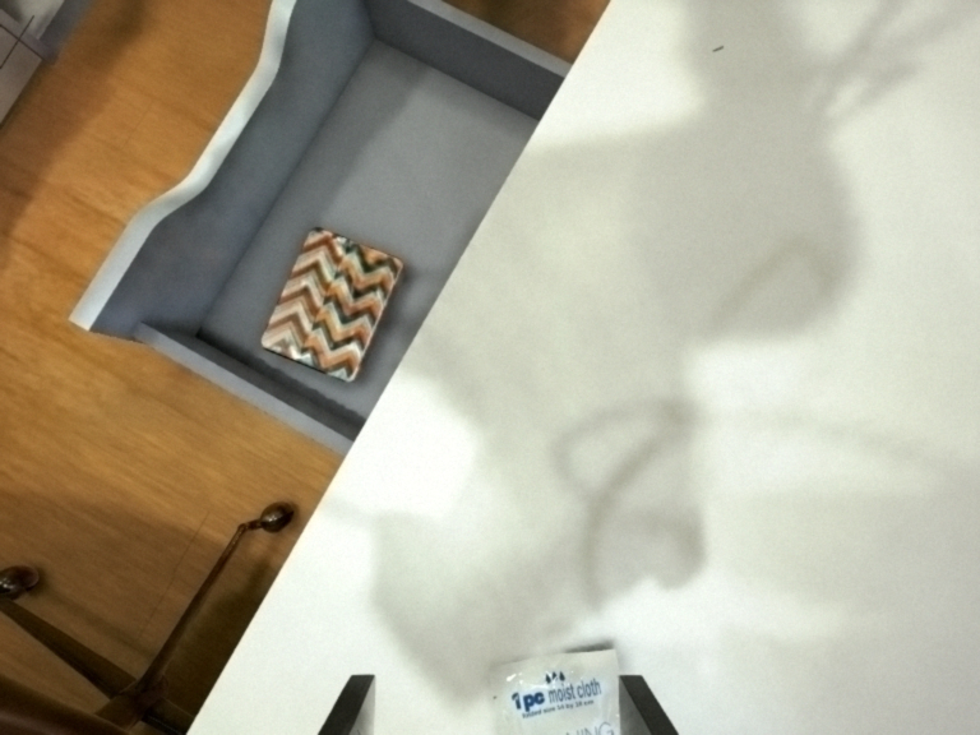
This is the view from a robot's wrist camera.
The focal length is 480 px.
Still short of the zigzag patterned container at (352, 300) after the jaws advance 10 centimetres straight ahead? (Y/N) Y
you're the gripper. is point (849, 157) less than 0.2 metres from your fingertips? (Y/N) N
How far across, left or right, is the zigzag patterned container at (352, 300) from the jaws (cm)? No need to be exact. 11 left
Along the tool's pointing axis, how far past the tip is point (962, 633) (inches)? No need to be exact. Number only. 3
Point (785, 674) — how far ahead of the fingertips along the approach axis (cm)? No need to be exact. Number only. 8
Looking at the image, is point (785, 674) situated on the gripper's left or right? right
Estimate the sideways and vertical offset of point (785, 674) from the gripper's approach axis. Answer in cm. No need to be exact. 13 right and 3 down
